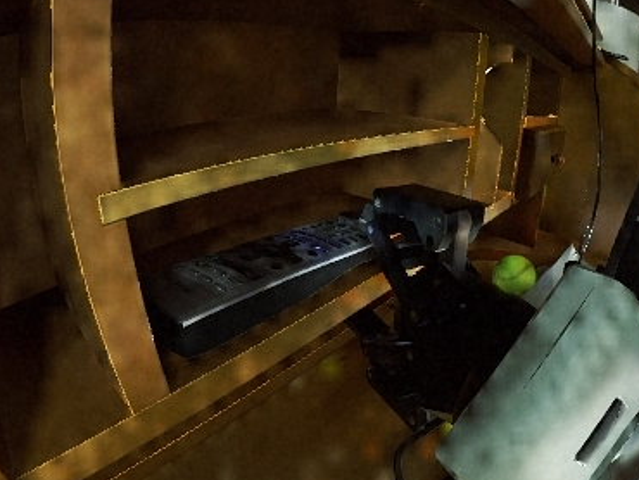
> From this vantage point, how far off is the small drawer at pixel (531, 180)? [centimetres] Tell me briefly.
Around 39.8 centimeters.
> Along the viewing direction, how far away is the spot at (215, 220)? [centimetres] Answer in a sentence.
The depth is 30.3 centimeters.
> Judging from the image, how far is the spot at (18, 473) from the small drawer at pixel (531, 180)? [centimetres] Tell me briefly.
Looks like 48.7 centimeters.
> Say which is more distant from the camera: the spot at (339, 232) or the spot at (18, 473). Answer in a sentence.
The spot at (339, 232), it's more distant.
> Of the spot at (66, 125) and the spot at (154, 221), which sits deeper in the scene? Answer in a sentence.
The spot at (154, 221) is deeper.
> Estimate the camera's range to the spot at (370, 423). [centimetres] Tell me briefly.
Roughly 31.5 centimeters.
